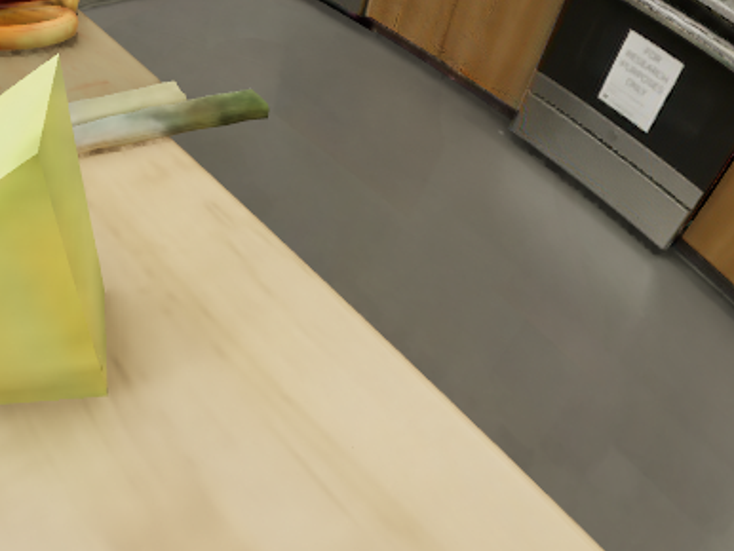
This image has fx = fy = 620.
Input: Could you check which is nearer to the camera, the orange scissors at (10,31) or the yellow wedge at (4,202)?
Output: The yellow wedge
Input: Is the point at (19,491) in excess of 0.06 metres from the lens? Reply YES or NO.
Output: YES
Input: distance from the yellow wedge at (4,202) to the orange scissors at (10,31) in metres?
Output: 0.212 metres
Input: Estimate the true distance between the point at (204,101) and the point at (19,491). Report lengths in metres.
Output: 0.171 metres
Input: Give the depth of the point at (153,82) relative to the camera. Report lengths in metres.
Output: 0.256 metres
